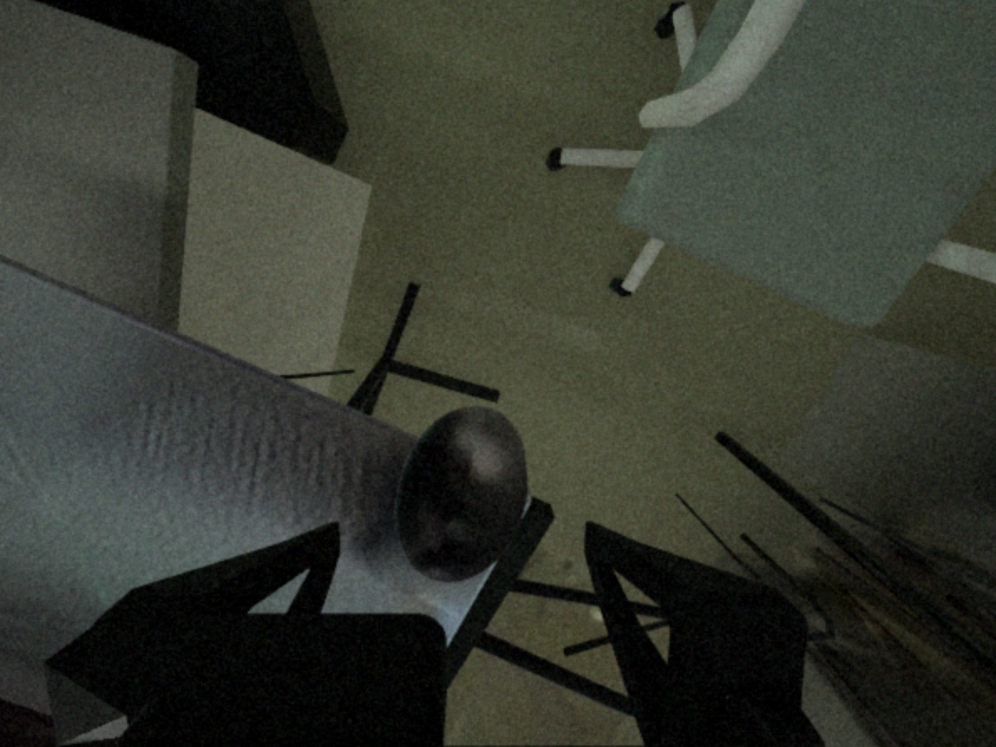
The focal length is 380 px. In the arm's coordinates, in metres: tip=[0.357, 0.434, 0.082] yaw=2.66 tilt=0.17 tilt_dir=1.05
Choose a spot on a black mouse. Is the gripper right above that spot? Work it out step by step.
Black mouse: pixel (462, 451)
Spot straight below the gripper: (463, 505)
Gap right in the image ≈ 0.000 m
Gap up in the image ≈ 0.022 m
Image right, in the arm's axes = (cos(yaw), sin(yaw)) = (cos(2.66), sin(2.66)) = (-0.886, 0.463)
Image up, in the arm's axes = (-sin(yaw), cos(yaw)) = (-0.463, -0.886)
Move = gap right * image right + gap up * image up = 0.000 * (-0.886, 0.463) + 0.022 * (-0.463, -0.886) = (-0.010, -0.019) m
Target = tip + move = (0.357, 0.434) + (-0.010, -0.019) = (0.347, 0.415) m
Length of the move = sqrt((-0.010)^2 + (-0.019)^2) = 0.021 m
Lined up (within 0.02 m)? 0.021 >= 0.02, so no
